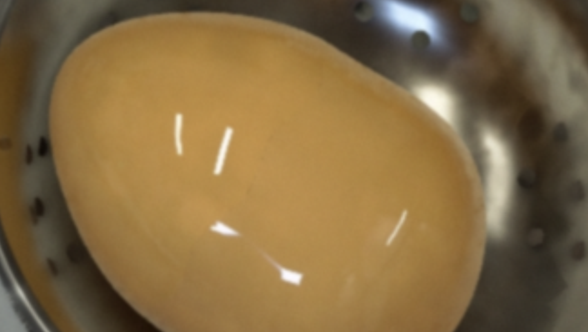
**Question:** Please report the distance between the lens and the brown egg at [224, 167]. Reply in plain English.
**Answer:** The camera is 52.3 centimetres from the brown egg at [224, 167].

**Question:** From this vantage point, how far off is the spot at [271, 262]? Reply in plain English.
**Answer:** I'd estimate 52.4 centimetres.

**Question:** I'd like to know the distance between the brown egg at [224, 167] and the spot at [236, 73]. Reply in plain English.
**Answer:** Approximately 1.3 centimetres.

